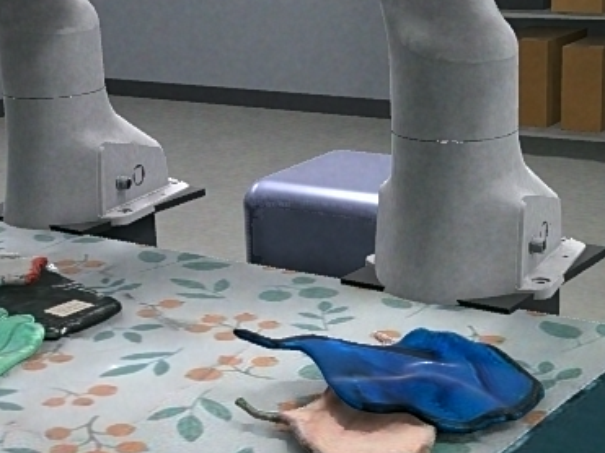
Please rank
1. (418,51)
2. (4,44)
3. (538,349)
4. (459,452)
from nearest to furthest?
(459,452), (538,349), (418,51), (4,44)

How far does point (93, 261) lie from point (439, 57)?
41.8cm

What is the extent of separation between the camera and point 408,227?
1.155m

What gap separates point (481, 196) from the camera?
3.714ft

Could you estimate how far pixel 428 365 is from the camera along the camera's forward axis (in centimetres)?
95.0

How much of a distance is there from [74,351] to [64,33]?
17.44 inches

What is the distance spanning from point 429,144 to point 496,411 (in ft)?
0.985

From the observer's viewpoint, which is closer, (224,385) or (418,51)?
(224,385)

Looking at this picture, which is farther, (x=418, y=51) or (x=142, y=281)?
(x=142, y=281)

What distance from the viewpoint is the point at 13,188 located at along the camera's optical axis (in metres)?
1.445

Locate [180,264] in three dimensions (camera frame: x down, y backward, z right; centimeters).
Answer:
(3.7, -128.8, -11.8)

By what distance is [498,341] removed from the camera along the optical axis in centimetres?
105.7

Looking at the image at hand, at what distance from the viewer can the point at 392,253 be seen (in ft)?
3.861

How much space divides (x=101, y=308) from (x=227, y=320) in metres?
0.108

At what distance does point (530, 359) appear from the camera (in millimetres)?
1017

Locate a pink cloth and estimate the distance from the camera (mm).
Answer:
(380, 445), 864 mm

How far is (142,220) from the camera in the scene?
1497 millimetres

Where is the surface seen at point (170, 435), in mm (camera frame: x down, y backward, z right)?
(143, -910, -90)
